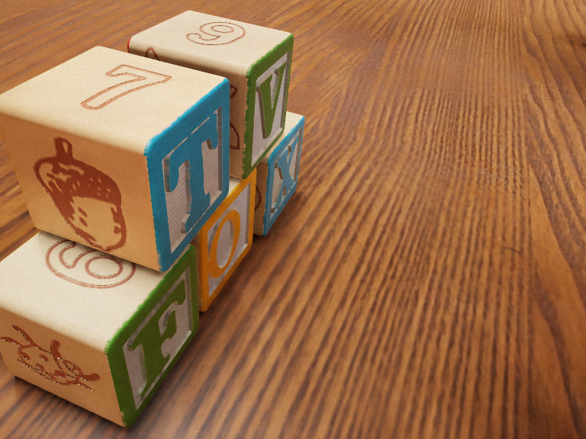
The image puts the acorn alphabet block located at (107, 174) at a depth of 0.079m.
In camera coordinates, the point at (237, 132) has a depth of 0.109m.
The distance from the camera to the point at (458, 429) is 0.106m.
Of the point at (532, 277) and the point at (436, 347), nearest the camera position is the point at (436, 347).
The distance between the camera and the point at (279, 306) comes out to 0.128m.
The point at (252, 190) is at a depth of 0.128m.
